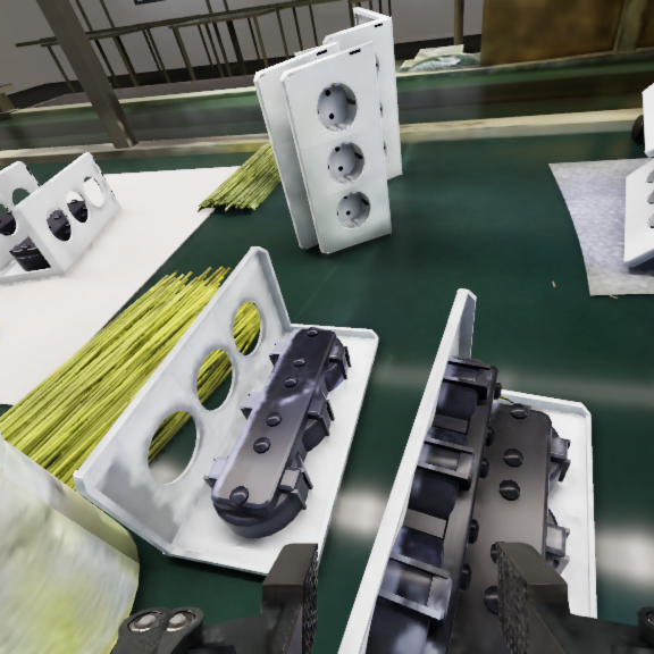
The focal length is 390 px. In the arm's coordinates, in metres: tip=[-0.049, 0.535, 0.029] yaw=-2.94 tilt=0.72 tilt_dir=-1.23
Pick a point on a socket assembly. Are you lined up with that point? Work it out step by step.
Socket assembly: pixel (252, 486)
Spot straight below the gripper: (419, 645)
Gap right in the image ≈ -0.084 m
Gap up in the image ≈ 0.074 m
Image right, in the arm's axes = (cos(yaw), sin(yaw)) = (cos(-2.94), sin(-2.94)) = (-0.980, -0.200)
Image up, in the arm's axes = (-sin(yaw), cos(yaw)) = (0.200, -0.980)
Move = gap right × image right + gap up × image up = -0.084 × (-0.980, -0.200) + 0.074 × (0.200, -0.980) = (0.097, -0.056) m
Target = tip + move = (-0.049, 0.535) + (0.097, -0.056) = (0.048, 0.479) m
Distance to move = √(0.097² + (-0.056)²) = 0.112 m
Lined up (within 0.02 m)? 0.112 ≥ 0.02, so no
